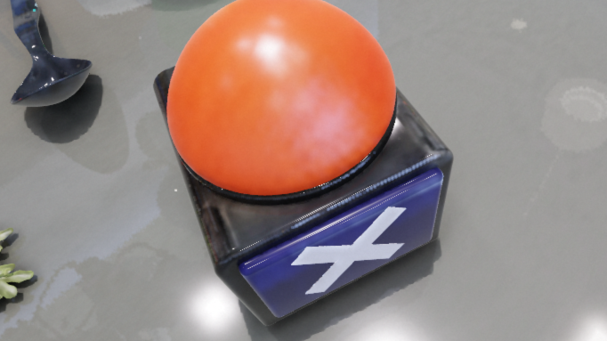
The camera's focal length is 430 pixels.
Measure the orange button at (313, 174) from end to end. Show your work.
Real size ≈ 12.1 cm
Edges: (226, 5), (366, 275)
Size in the image = √((366 − 226)² + (275 − 5)²) = 304 px
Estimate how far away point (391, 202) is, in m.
0.15
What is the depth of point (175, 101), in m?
0.15
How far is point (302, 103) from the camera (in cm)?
13.6
